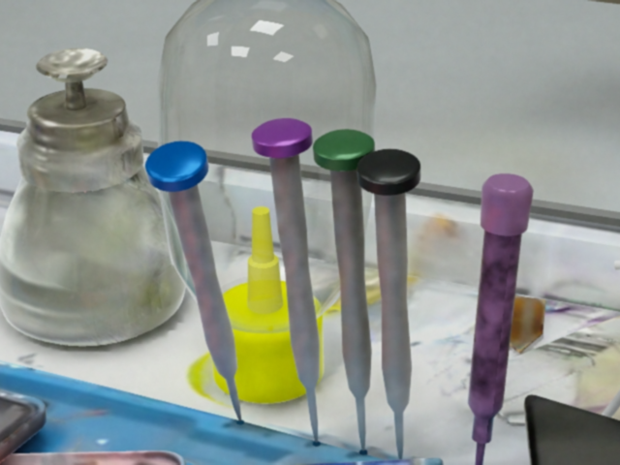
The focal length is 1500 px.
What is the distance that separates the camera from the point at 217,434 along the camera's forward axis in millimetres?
519

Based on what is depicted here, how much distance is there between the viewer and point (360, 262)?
1.524ft

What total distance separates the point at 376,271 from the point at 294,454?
127 millimetres

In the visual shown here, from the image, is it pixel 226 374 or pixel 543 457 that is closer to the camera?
pixel 543 457

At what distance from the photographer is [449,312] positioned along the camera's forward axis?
0.588 meters

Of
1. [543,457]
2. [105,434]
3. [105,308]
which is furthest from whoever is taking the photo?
[105,308]

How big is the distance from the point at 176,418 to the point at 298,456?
0.049 meters

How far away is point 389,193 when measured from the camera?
0.428 meters

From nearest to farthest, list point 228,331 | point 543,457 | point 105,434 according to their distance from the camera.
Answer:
point 543,457, point 228,331, point 105,434

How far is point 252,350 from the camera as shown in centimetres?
52.6

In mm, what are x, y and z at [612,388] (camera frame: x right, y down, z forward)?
(107, 56, 535)

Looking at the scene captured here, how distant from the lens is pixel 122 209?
0.559 m

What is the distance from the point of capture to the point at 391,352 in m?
0.469

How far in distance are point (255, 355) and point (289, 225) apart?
0.077m

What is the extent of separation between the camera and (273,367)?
0.529m

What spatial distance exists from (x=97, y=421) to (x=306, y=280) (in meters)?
0.103

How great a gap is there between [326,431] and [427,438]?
0.035 meters

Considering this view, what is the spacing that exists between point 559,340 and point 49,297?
191 millimetres

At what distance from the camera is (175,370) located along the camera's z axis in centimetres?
55.8

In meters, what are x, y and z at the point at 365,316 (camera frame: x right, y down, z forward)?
(0.018, 0.027, 0.476)

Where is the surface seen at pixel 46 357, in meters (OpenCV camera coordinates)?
(-0.100, 0.047, 0.568)

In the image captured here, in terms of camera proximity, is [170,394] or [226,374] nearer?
[226,374]

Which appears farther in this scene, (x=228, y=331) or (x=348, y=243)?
(x=228, y=331)
